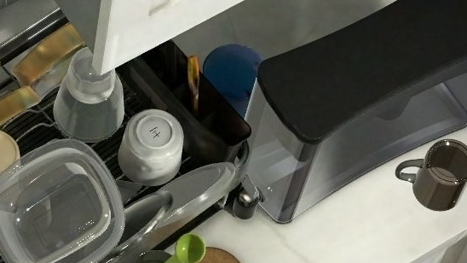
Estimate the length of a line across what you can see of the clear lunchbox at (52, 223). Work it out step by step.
Real size ≈ 11.7 cm
Edge pixels: (26, 175), (70, 254)
Size in the image = sqrt((70 - 26)^2 + (254 - 175)^2) = 90 px
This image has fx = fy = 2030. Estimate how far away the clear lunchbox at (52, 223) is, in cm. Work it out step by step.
Depth = focal length * real size / size in the image = 2030 * 11.7 / 90 = 263.9 cm
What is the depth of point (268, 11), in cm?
296.5
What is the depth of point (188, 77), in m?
2.69
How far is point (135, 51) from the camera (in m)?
2.46
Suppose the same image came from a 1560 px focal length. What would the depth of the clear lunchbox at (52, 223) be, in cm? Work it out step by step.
Depth = focal length * real size / size in the image = 1560 * 11.7 / 90 = 202.8 cm
